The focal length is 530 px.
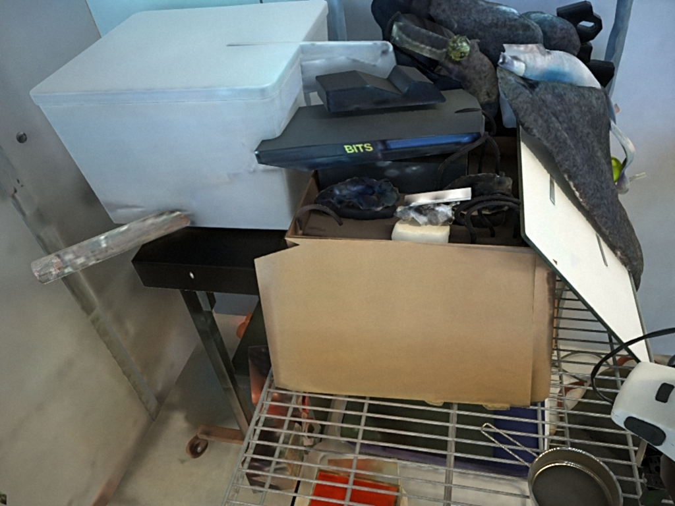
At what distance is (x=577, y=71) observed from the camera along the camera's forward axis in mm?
792

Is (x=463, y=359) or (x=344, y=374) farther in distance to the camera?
(x=344, y=374)

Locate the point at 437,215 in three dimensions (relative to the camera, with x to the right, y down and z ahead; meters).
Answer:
(0.127, -0.048, 0.679)

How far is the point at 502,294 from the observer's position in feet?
2.151

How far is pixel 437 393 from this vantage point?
2.348 ft

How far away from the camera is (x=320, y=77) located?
2.682 ft

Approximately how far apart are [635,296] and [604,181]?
18.1 centimetres

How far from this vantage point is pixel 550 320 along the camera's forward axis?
2.136 feet

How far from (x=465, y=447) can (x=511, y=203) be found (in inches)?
24.69

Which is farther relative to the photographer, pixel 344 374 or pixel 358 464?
pixel 358 464

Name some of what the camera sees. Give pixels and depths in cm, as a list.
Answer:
- silver pot (579, 473): 63.0 cm
- brown cardboard box (366, 333): 71.2 cm

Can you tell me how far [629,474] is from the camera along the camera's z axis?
1.215 meters

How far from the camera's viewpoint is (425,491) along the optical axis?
3.478 ft

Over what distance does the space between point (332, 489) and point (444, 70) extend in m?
0.693

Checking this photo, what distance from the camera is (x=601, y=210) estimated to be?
79.6cm

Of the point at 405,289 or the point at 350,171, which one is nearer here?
the point at 405,289

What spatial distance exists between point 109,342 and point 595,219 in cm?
115.0

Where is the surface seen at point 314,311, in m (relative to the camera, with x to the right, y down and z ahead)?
(-0.031, 0.079, 0.719)
